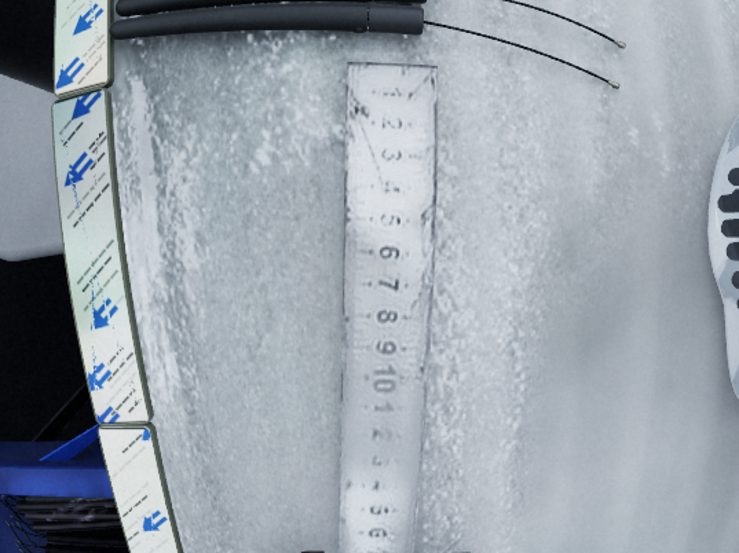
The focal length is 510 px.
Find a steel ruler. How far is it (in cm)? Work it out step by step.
Pixel: (381, 336)
Edges: (341, 362), (429, 363)
Apparent span = sqrt((429 - 341)^2 + (363 - 362)^2) = 88 px
Real span ≈ 2.8 cm
Distance = focal length * real span / apparent span = 510 * 2.8 / 88 = 16.2 cm
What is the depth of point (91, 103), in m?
0.144
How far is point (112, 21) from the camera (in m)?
0.140
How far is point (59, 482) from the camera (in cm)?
24.8
